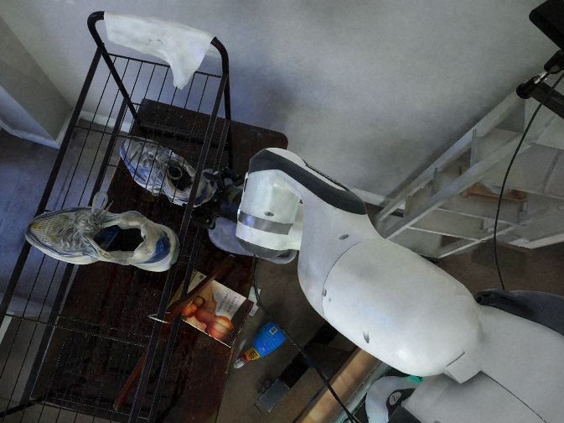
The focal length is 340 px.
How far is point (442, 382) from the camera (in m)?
0.289
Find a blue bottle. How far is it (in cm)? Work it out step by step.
Position in the image: (273, 338)
Endpoints: (246, 356), (279, 329)
Apparent size = √((279 − 246)² + (356 − 329)²) = 43 px
True size ≈ 20.3 cm
Depth = focal length × true size ÷ apparent size = 340 × 20.3 ÷ 43 = 160.5 cm
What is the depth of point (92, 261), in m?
0.641
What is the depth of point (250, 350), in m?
1.606
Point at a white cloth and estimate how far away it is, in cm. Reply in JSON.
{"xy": [132, 29], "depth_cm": 66.8}
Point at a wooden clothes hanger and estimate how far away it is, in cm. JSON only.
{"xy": [168, 318], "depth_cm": 72.0}
